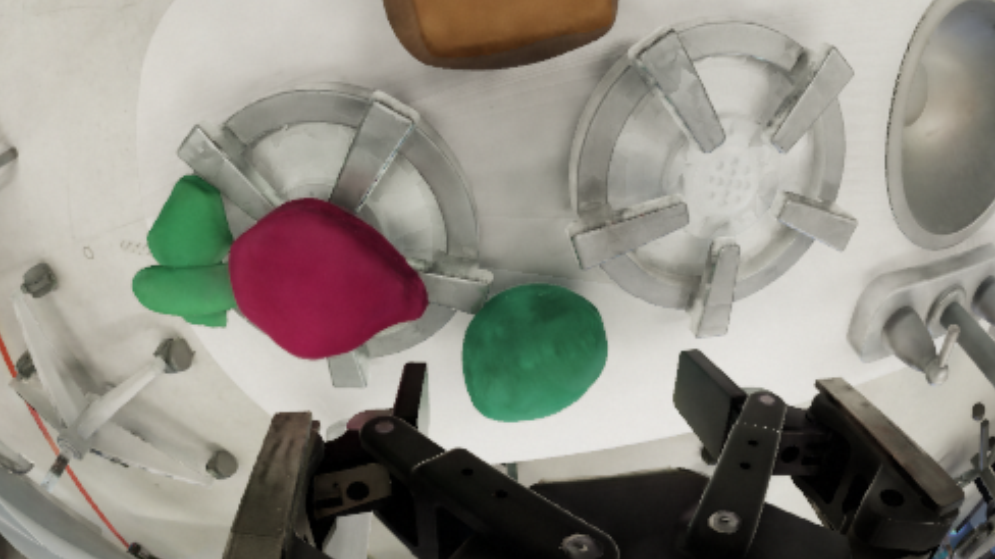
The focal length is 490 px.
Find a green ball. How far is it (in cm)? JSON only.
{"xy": [506, 378], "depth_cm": 17.1}
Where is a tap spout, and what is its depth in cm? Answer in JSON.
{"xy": [981, 347], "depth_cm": 16.5}
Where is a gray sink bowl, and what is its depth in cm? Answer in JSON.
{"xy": [936, 174], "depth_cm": 21.8}
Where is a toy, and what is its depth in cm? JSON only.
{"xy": [343, 264], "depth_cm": 15.3}
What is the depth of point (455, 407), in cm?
26.3
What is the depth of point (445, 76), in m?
0.176
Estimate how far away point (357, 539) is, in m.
0.216
